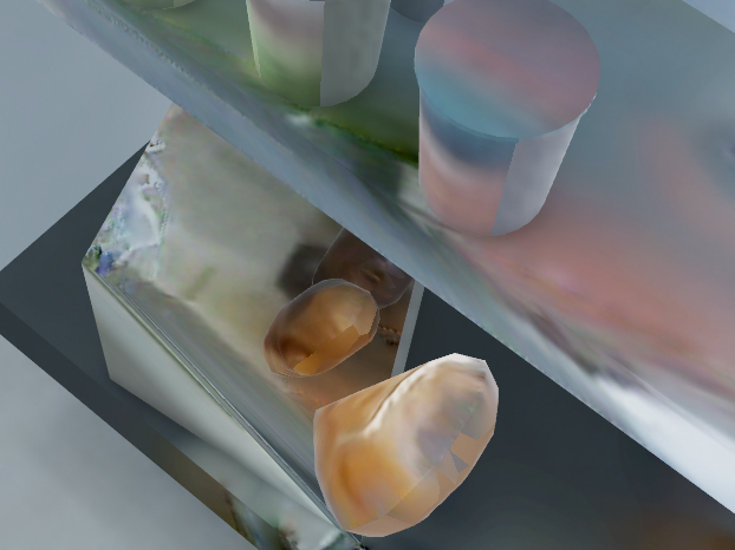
Guess how far the surface at column 114, row 348 is from the lens. 1360 millimeters
I'd like to know the distance between the surface at column 408, row 419 and the surface at column 278, row 208. 303 millimeters
How far does the surface at column 437, row 458 sit from the surface at column 292, row 302? 202 millimeters
How far off is the surface at column 408, row 419 from whoever took this picture? 1037 millimeters
